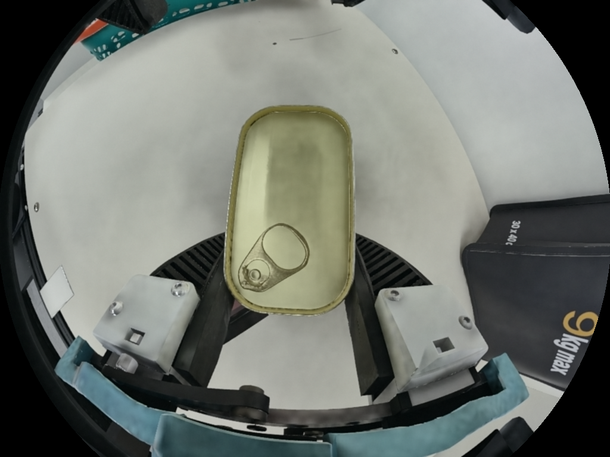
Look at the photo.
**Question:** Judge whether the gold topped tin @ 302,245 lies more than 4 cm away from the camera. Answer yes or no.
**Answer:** yes

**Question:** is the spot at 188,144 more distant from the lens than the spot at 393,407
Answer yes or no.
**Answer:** yes

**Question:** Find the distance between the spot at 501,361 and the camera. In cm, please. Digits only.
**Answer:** 4.0

